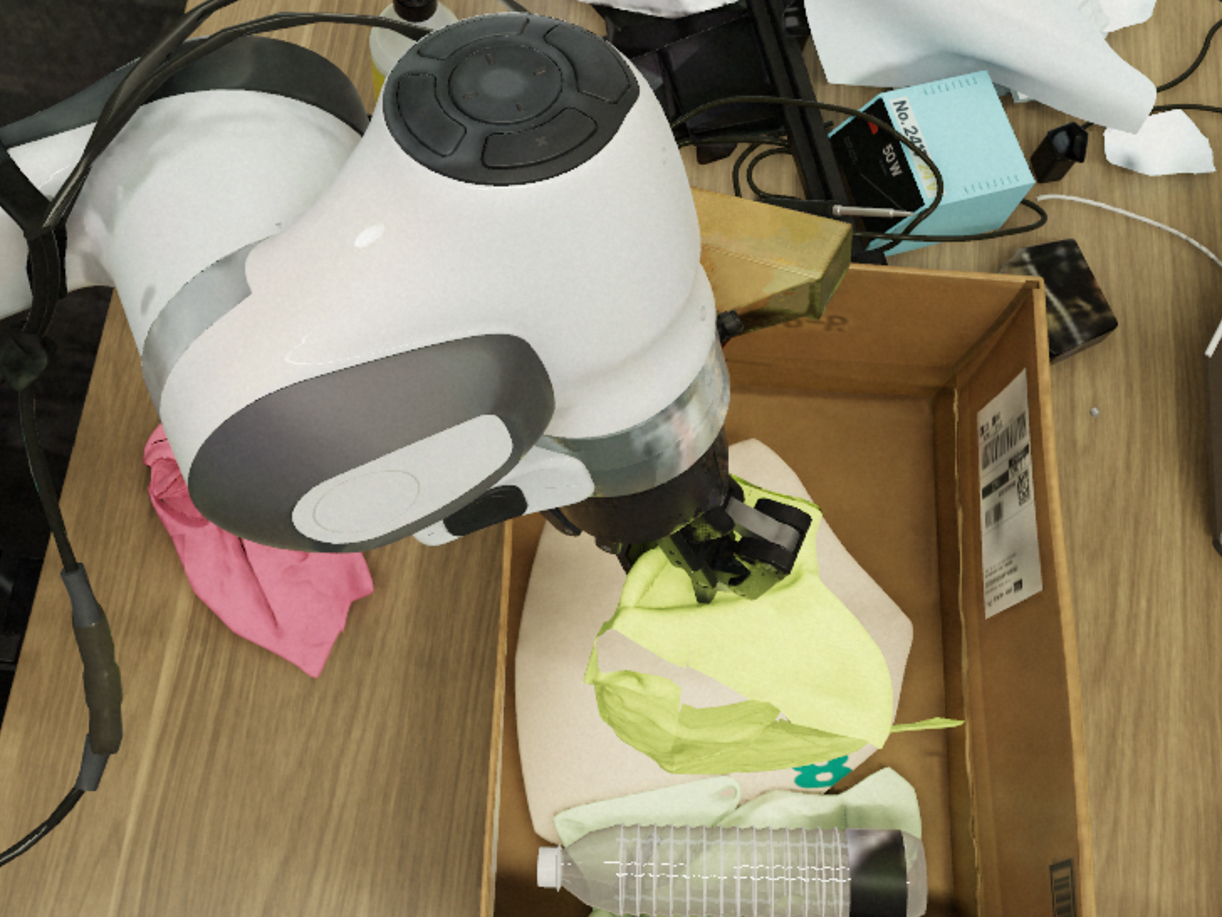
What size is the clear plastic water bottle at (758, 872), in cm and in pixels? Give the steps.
Real span ≈ 26.4 cm
Opposite edges: (537, 867), (926, 876)
Span in pixels = √((926 - 537)² + (876 - 867)²) = 389 px
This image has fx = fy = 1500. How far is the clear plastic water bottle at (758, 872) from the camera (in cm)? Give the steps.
Depth = focal length × real span / span in pixels = 1500 × 26.4 / 389 = 101.8 cm
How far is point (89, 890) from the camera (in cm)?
107.0
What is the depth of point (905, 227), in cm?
125.4
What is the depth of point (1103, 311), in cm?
126.8
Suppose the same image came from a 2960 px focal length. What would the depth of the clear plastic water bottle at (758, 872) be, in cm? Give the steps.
Depth = focal length × real span / span in pixels = 2960 × 26.4 / 389 = 200.9 cm
